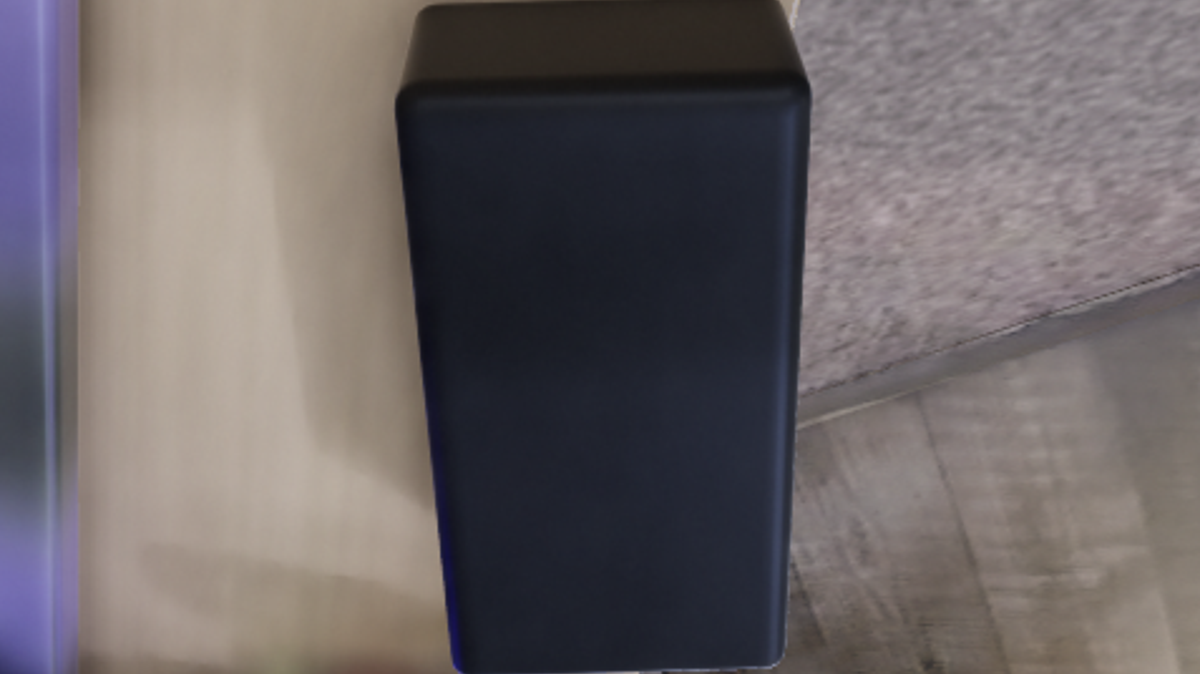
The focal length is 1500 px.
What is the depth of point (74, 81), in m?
0.300
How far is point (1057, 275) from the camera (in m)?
1.205
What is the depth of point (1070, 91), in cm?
112.3
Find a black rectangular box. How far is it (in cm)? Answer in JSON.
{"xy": [630, 401], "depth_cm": 29.4}
